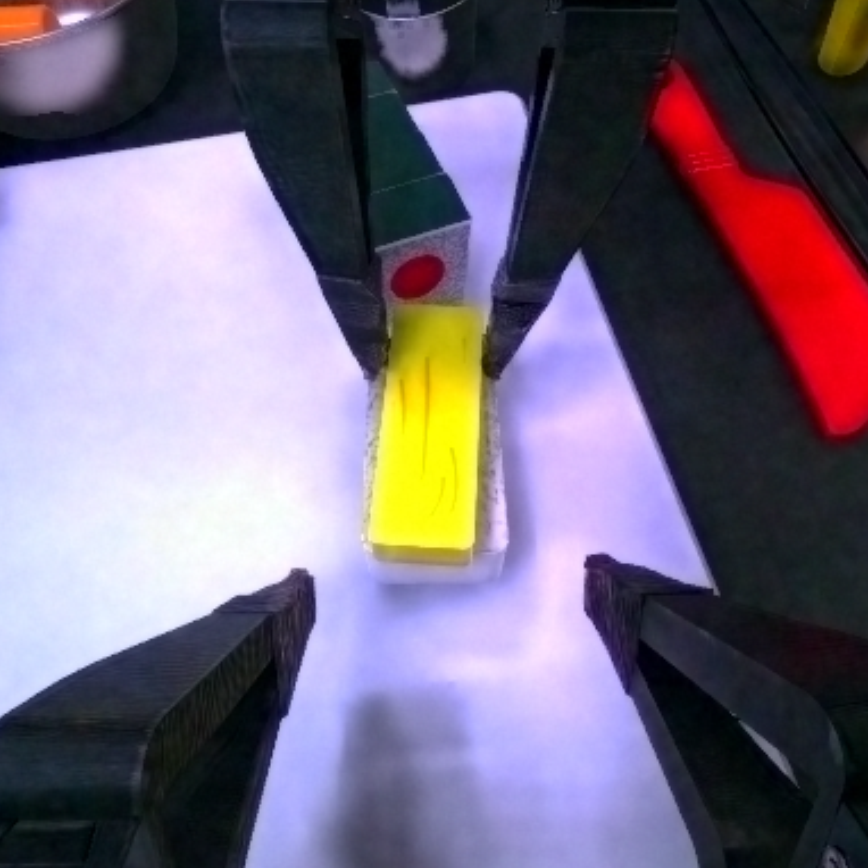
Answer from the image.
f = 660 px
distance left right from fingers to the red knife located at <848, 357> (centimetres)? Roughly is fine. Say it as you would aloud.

Right: fourteen centimetres.

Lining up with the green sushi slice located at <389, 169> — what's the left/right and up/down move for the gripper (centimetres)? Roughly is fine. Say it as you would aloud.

Left: two centimetres / up: seven centimetres.

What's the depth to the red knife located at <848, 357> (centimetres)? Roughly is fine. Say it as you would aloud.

Twenty-two centimetres.

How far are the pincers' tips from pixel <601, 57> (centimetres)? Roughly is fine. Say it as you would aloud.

Ten centimetres.

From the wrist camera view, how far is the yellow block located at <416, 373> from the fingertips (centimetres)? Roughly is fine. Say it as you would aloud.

Six centimetres.

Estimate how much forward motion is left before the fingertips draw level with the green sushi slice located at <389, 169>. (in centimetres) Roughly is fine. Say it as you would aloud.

Twelve centimetres.

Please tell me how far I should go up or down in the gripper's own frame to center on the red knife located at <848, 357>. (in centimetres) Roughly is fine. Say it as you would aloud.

Up: two centimetres.

